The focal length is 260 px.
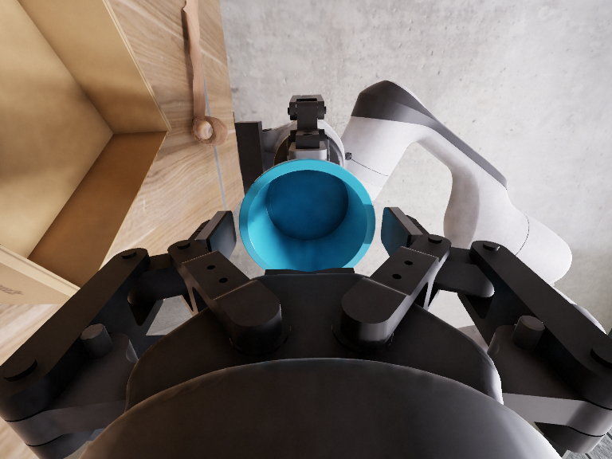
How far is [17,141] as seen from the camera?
0.197m

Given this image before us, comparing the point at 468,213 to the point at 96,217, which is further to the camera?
the point at 468,213

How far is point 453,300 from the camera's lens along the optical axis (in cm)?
110.1

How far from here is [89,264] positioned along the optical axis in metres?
0.197

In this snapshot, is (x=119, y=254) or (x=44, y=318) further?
(x=44, y=318)

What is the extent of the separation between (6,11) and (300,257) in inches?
11.24

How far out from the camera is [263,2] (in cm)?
69.8

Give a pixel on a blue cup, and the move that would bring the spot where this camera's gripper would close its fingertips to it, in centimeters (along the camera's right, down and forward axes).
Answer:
(294,198), offset (-0.9, -1.5, 2.2)

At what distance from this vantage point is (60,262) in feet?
0.651

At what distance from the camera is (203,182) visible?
55.3cm

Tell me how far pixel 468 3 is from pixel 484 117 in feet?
1.011

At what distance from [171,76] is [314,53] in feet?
1.548

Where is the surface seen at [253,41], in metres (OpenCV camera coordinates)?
(-0.151, -0.536, 0.733)

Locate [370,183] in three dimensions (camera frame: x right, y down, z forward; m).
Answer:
(0.096, -0.068, 0.380)

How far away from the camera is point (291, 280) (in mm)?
83

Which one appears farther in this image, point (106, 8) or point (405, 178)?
point (405, 178)

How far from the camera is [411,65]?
75.6cm

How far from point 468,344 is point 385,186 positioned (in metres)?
0.894
